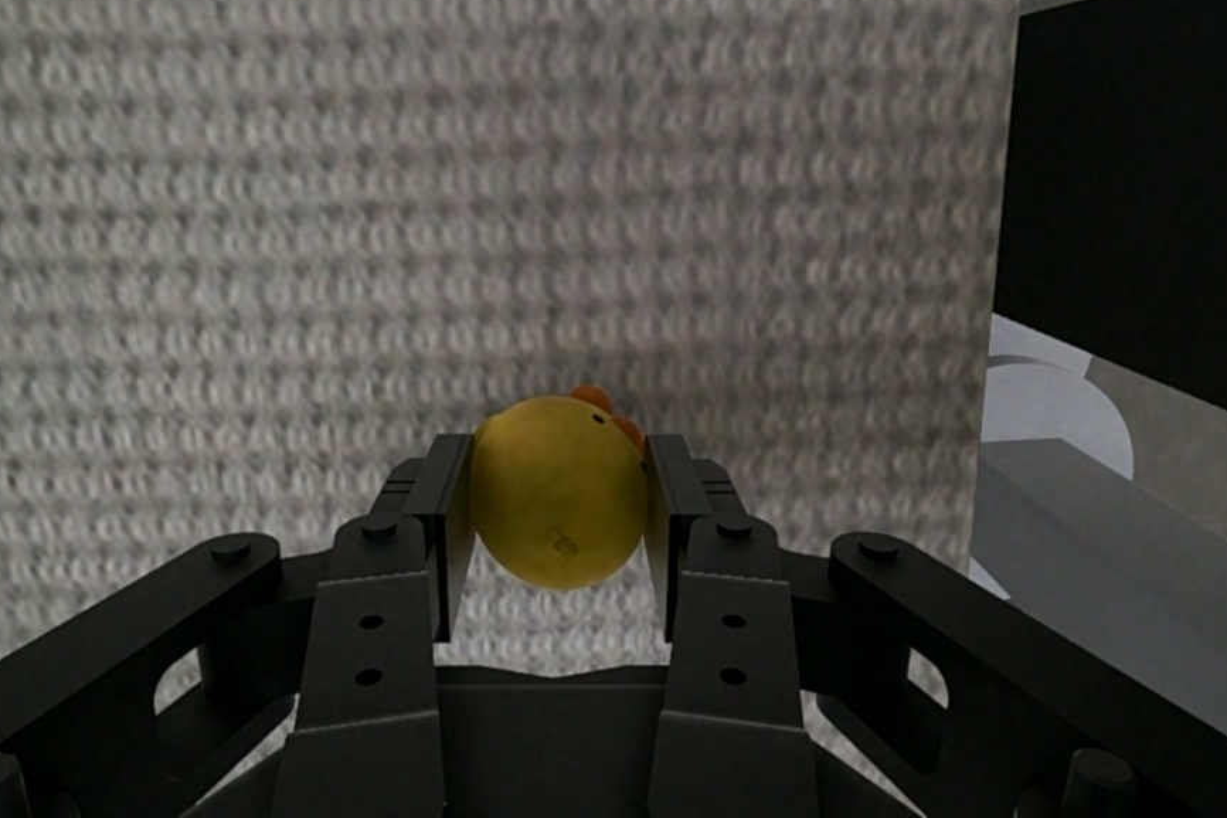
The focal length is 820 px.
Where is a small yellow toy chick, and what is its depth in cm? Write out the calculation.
Location: (567, 509)
Edges: (558, 397), (558, 589)
Apparent size = 589 − 397 = 192 px
Actual size ≈ 3.5 cm
Depth = focal length × actual size ÷ apparent size = 820 × 3.5 ÷ 192 = 14.9 cm
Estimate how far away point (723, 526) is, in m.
0.11
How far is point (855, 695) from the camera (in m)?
0.11
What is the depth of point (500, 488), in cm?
14.2
